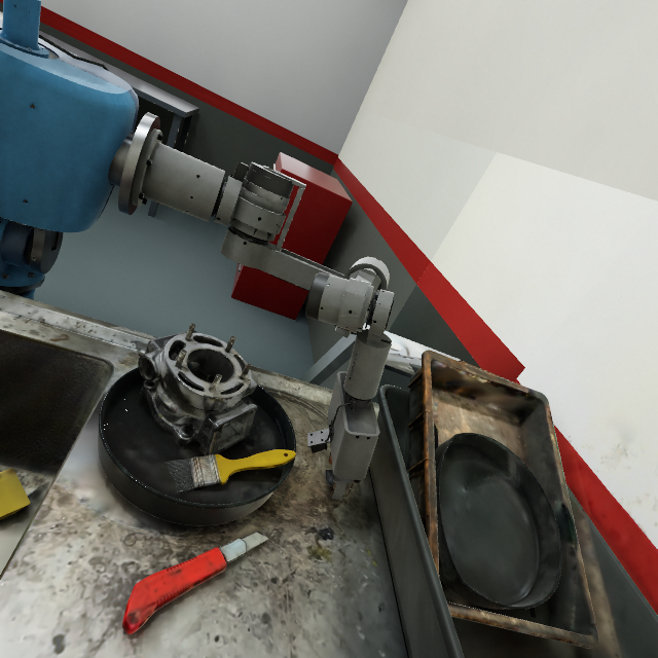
(1) Is it the spot at pixel (43, 424) or the black round pan near (475, 548) that's closer to the camera?
Solution: The black round pan near (475, 548)
(2) Is it the black round basin near (120, 428) or the red utility knife near (160, 594) that's closer to the camera?
Solution: The red utility knife
(3) Is it the spot at pixel (170, 531) or the spot at pixel (0, 616) that's closer to the camera?
Solution: The spot at pixel (0, 616)
(4) Is it the spot at pixel (529, 545) or the yellow paint brush near (209, 477) that's closer to the camera?
Solution: The yellow paint brush near (209, 477)
